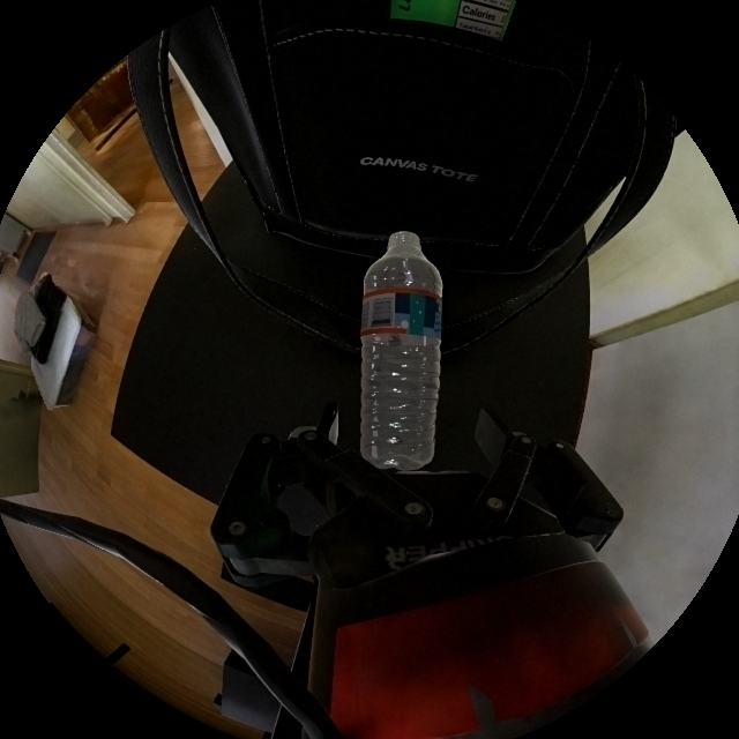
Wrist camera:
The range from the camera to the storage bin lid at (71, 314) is 586 millimeters.
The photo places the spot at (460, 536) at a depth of 66 millimeters.
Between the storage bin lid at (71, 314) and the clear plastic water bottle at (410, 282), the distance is 1261 millimeters.
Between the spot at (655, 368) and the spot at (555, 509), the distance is 679 millimeters.
